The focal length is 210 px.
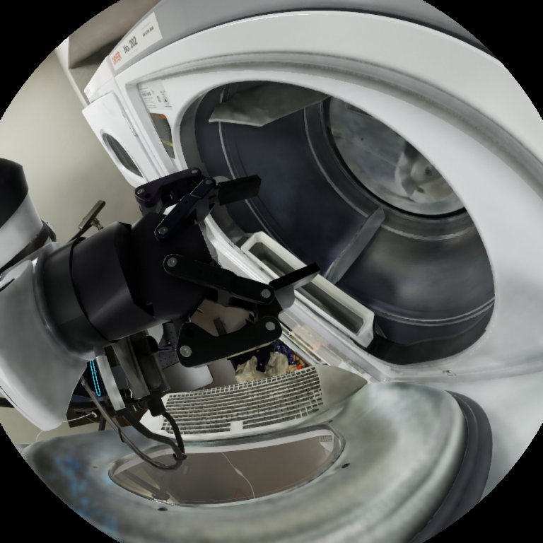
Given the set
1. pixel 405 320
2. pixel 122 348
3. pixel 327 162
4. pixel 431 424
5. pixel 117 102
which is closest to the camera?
pixel 431 424

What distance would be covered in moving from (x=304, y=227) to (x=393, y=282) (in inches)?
13.32

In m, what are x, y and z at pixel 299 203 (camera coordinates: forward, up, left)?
(0.697, 0.229, -0.095)

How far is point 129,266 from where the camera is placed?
0.335 feet

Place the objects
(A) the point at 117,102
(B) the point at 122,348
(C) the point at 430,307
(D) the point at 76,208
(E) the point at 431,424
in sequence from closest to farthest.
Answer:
(E) the point at 431,424
(B) the point at 122,348
(A) the point at 117,102
(C) the point at 430,307
(D) the point at 76,208

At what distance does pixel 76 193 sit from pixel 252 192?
63.95 inches

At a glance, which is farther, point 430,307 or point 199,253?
point 430,307

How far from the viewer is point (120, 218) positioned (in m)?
1.396

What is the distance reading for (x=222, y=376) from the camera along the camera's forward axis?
1.766 meters

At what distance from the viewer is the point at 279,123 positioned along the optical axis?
536mm

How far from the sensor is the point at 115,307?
90mm

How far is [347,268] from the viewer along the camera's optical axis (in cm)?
65.6

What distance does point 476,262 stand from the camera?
0.332 meters

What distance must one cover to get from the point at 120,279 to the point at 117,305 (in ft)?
0.047

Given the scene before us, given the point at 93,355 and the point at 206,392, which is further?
the point at 206,392

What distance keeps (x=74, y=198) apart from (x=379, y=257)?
1823mm

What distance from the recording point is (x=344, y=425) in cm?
21.3

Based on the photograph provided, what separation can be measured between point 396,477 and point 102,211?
6.129 feet

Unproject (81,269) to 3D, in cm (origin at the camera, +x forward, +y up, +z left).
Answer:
(8.1, 0.1, 9.9)

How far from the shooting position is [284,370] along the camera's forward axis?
4.701 ft

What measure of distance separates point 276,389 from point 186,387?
2.093 feet

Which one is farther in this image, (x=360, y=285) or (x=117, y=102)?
(x=360, y=285)

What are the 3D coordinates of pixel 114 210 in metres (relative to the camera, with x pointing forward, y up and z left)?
(1.316, 0.478, 1.225)
